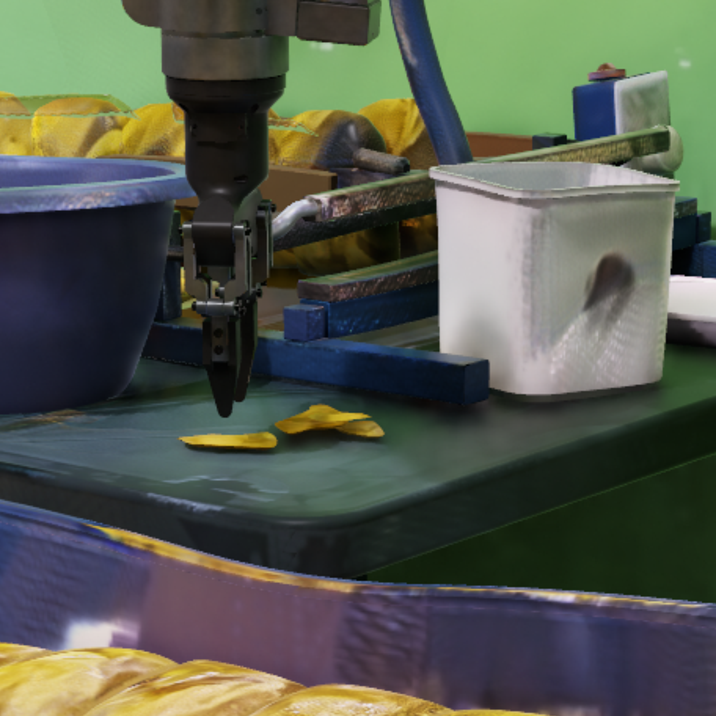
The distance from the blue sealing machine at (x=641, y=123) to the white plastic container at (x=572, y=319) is 1.7 feet.
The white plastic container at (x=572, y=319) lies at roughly 7.4 feet from the camera.
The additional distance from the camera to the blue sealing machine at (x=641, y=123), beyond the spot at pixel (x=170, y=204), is 1.5 feet.
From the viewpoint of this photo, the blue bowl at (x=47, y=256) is 7.3 feet away.
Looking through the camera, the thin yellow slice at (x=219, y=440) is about 7.1 feet away.
